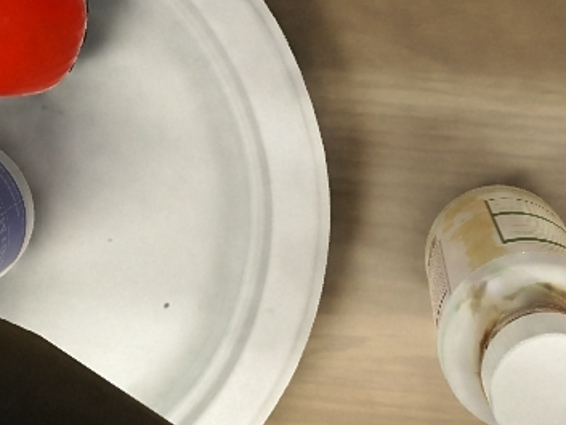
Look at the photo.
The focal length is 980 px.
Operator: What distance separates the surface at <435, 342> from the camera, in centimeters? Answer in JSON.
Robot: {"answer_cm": 29.7}
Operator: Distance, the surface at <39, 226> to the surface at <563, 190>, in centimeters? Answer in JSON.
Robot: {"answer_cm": 15.5}
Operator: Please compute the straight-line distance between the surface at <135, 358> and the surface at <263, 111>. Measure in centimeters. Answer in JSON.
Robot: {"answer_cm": 9.3}
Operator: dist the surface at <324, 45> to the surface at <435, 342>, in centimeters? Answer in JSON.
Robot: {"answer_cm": 9.6}
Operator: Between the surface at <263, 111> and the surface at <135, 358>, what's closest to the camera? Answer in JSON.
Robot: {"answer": "surface at <263, 111>"}
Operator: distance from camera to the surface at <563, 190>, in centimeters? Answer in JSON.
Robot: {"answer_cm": 28.1}
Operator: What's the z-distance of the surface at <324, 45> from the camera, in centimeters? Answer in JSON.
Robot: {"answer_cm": 27.7}
